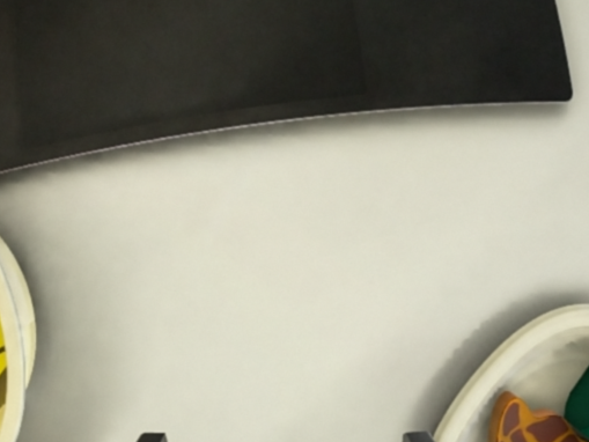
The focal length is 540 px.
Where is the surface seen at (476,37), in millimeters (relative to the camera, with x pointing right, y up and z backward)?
(79, 82, -218)

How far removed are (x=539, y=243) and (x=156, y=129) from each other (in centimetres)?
18.0

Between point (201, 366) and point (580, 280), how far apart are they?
0.19 meters

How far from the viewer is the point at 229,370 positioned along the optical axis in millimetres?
234

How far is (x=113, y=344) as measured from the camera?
233mm

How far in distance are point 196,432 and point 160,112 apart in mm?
146

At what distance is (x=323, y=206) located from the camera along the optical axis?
0.23 metres

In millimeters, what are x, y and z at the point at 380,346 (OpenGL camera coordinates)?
(39, -56, -235)

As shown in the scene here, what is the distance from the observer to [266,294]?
23.3cm

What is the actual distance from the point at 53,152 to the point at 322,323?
0.464 feet

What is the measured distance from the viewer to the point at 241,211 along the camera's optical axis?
0.762ft

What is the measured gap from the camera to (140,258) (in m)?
0.23

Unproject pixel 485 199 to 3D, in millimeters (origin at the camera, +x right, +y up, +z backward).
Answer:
(86, 11, -234)

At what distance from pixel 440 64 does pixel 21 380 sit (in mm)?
210

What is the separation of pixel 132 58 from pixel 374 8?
0.343 feet

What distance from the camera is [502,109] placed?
233 mm

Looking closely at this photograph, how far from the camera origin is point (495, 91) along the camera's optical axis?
219mm

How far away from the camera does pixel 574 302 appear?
9.26 inches
